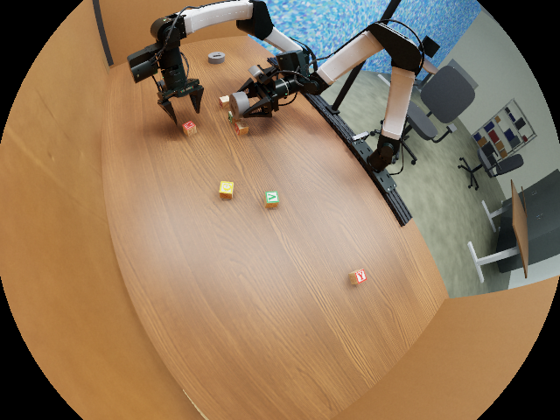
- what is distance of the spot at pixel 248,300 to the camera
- 38.7 centimetres
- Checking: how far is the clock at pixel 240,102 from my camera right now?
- 44.5 centimetres
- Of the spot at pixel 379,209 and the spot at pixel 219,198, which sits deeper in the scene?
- the spot at pixel 379,209
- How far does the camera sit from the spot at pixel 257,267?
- 41.9 centimetres
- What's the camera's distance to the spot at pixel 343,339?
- 39.0 centimetres
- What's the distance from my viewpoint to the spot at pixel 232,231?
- 43.6 centimetres
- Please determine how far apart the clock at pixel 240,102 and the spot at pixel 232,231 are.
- 32.0 centimetres
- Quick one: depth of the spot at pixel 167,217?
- 41.1 centimetres
